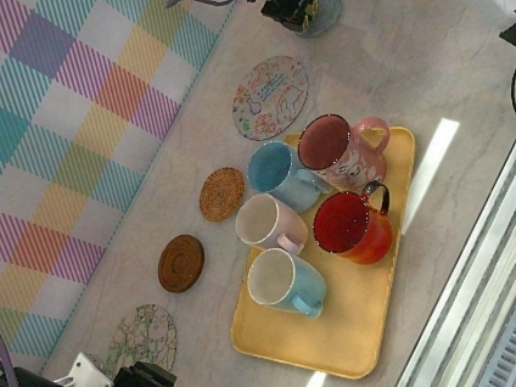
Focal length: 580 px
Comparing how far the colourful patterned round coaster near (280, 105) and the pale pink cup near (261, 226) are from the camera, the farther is the colourful patterned round coaster.
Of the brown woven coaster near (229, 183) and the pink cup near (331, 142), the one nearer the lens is the pink cup.
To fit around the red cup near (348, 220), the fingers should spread 110 mm.
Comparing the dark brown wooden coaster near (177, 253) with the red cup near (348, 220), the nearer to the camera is the red cup.
